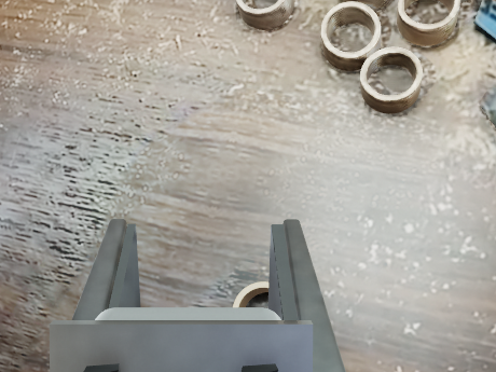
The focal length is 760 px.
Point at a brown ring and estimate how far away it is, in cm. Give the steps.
Position in the image: (424, 39)
Endpoints: (397, 11), (459, 11)
Size in the image = 459 - 397 = 62 px
True size ≈ 2.0 cm
Distance from the camera = focal length * true size / size in the image = 760 * 2.0 / 62 = 24.5 cm
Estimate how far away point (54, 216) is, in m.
0.28
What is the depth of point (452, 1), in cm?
25.8
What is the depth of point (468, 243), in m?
0.25
